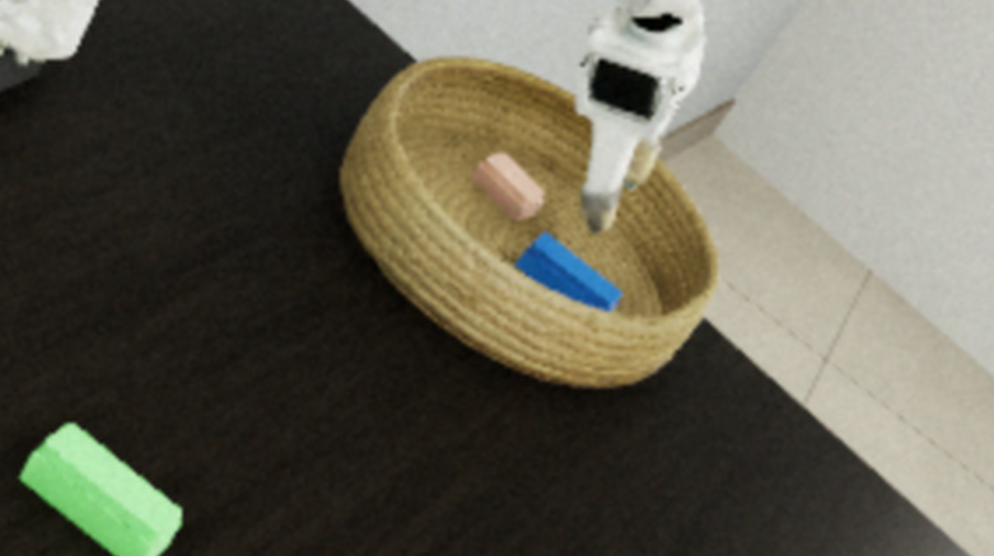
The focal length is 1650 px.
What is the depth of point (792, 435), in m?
0.935
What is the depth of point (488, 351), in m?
0.817
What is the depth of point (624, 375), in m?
0.854
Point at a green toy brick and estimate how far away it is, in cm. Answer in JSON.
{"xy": [117, 501], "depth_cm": 59.7}
